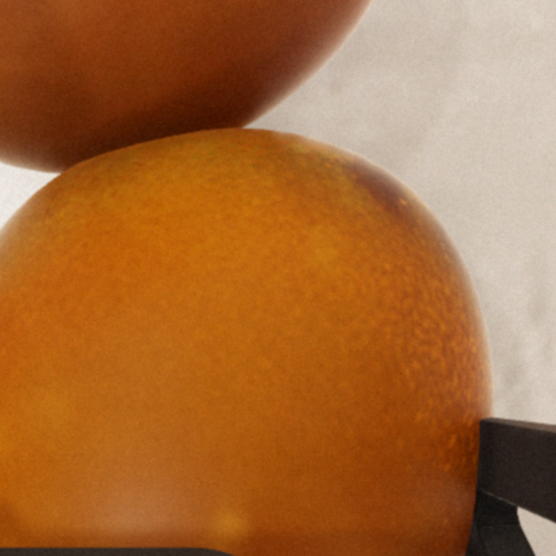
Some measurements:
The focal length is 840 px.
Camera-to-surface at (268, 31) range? 0.112 meters
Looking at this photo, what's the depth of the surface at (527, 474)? 0.098 meters
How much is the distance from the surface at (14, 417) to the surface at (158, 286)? 0.025 meters
